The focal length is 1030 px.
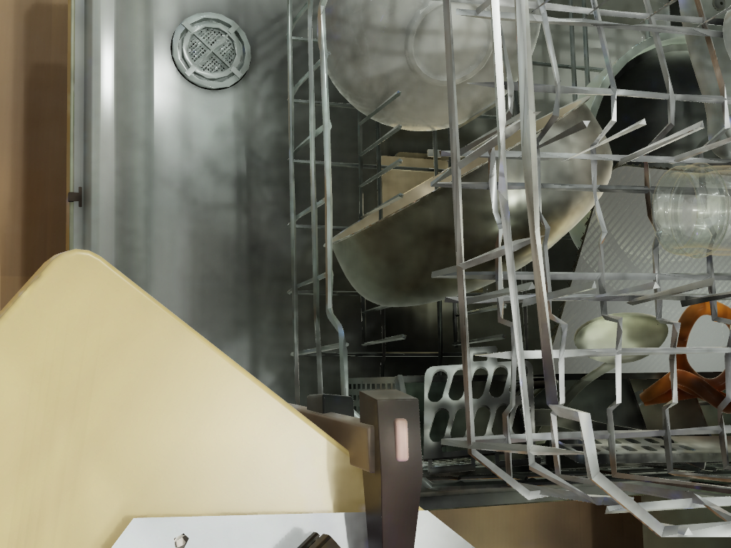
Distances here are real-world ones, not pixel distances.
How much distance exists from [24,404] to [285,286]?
58.7cm

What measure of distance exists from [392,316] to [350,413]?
1.713ft

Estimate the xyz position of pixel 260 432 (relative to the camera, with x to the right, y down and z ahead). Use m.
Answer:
(-0.044, 0.067, 0.433)

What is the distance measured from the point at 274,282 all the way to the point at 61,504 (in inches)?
23.12

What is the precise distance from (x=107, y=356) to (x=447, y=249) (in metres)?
0.385

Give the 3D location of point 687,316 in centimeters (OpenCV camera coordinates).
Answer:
(26.9, 3.6, 85.8)

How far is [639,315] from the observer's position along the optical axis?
2.653 feet

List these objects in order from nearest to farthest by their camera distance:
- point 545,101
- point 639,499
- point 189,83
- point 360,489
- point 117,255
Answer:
point 360,489
point 117,255
point 189,83
point 545,101
point 639,499

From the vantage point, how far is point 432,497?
1.005 metres

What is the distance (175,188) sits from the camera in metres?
0.964

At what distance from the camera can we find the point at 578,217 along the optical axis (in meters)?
0.798

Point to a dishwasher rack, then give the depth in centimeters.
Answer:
[702,33], 68.2 centimeters

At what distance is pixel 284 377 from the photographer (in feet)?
3.205

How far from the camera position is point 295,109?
39.97 inches

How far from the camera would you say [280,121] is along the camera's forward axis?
3.308ft

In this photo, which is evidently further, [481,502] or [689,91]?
[481,502]

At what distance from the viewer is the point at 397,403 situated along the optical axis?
1.357ft

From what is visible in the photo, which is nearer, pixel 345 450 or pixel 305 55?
pixel 345 450
